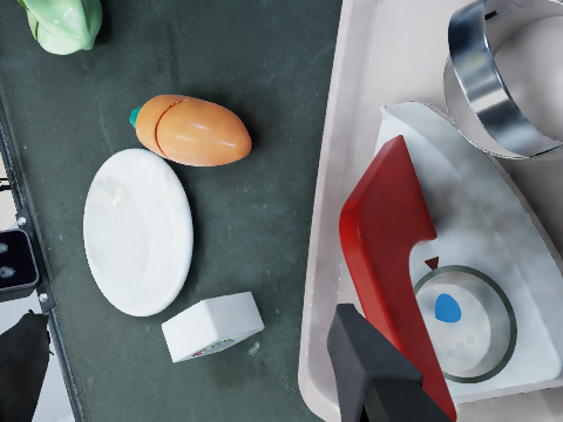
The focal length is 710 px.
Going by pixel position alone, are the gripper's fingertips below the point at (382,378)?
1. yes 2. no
2
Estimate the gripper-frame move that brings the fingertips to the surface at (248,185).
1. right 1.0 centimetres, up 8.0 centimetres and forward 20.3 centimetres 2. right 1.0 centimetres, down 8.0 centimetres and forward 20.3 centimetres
2
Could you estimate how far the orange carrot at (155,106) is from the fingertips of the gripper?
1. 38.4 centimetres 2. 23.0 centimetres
2
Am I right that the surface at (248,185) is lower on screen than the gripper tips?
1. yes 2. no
2
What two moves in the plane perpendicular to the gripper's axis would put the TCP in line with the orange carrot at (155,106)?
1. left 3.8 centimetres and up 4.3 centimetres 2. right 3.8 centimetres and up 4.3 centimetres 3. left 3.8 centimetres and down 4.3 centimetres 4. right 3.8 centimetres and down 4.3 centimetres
3
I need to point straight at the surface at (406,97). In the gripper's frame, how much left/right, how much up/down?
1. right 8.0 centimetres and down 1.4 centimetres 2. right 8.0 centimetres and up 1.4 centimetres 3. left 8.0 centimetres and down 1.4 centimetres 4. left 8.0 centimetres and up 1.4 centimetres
1
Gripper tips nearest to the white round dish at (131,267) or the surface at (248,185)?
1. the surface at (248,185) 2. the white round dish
1
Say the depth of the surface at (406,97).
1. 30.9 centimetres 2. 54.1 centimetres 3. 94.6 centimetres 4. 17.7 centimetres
1
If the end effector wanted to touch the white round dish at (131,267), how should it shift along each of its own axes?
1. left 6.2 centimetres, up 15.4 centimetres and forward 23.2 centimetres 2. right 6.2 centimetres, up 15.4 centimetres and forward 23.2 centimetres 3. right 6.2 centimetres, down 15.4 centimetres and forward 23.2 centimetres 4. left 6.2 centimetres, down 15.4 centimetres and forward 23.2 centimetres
4
